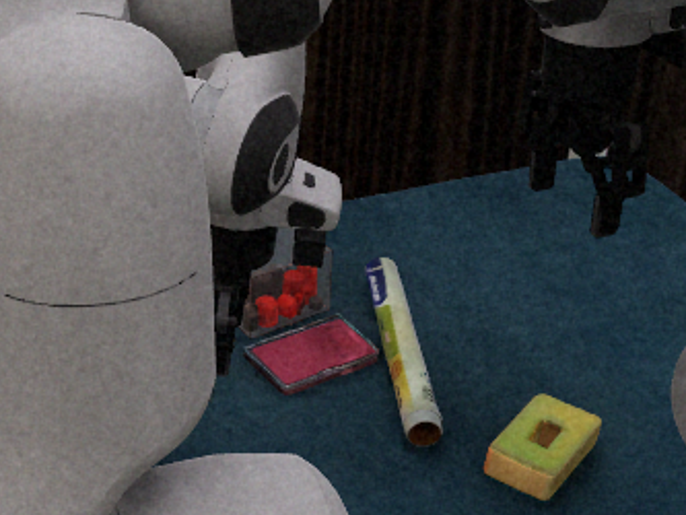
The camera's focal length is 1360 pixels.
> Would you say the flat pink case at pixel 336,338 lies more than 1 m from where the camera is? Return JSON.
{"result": true}
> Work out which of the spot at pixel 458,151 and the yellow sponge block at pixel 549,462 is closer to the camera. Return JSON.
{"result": "yellow sponge block at pixel 549,462"}
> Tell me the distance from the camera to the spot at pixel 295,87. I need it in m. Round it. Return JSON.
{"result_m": 1.1}
